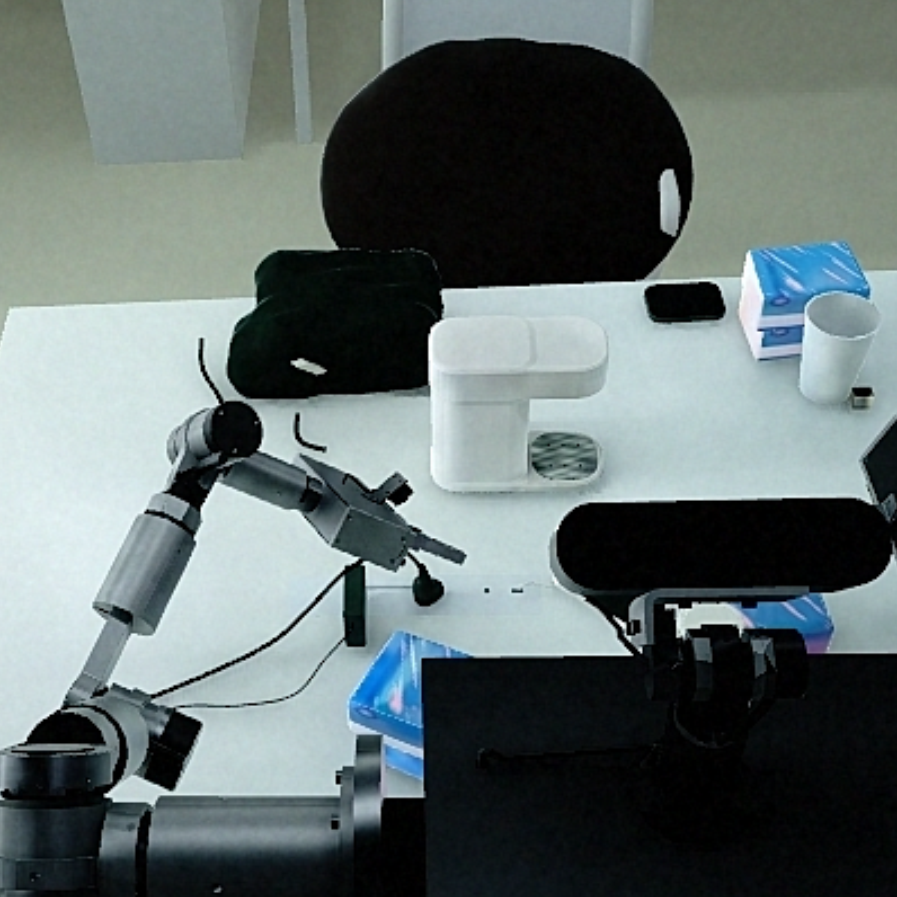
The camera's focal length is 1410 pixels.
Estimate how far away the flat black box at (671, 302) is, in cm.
187.4
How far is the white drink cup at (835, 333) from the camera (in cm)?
172.9
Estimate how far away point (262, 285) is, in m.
1.893
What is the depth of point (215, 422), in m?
1.246
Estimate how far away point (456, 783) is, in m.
0.772
